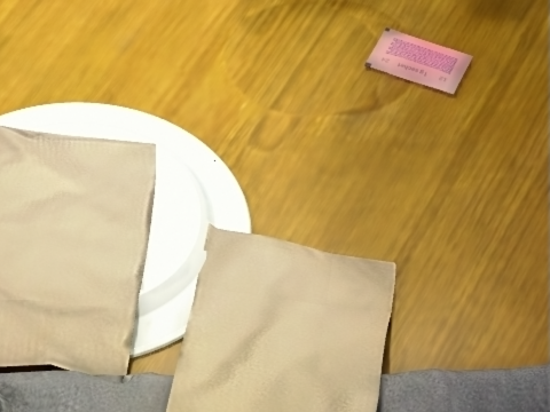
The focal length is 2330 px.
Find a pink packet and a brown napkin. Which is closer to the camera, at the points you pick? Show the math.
Pink packet: pixel (403, 56), depth ≈ 135.9 cm
Brown napkin: pixel (306, 349), depth ≈ 119.8 cm
Depths: 119.8 < 135.9
Answer: brown napkin
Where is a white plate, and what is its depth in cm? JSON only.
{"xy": [173, 237], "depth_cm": 124.8}
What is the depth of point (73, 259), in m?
1.234
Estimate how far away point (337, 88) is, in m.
1.345
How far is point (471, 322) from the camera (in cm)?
123.1
